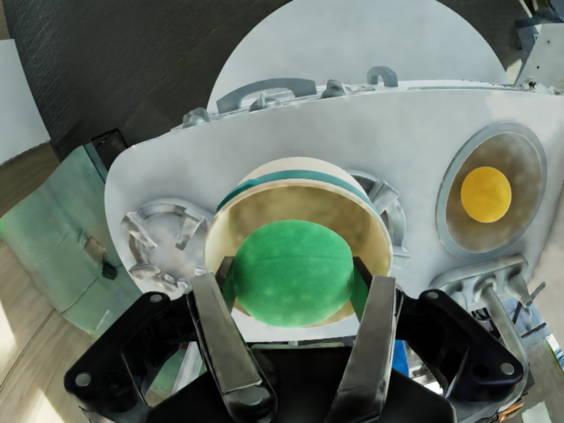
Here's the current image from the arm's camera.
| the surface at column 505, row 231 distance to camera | 24.3 cm |
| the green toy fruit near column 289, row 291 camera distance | 11.5 cm |
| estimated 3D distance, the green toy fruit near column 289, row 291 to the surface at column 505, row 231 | 30.5 cm |
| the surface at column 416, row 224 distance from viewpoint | 23.6 cm |
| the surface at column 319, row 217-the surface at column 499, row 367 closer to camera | The surface at column 499, row 367 |
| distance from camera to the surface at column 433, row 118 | 18.6 cm |
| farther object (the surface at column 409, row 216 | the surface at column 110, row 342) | The surface at column 409, row 216 |
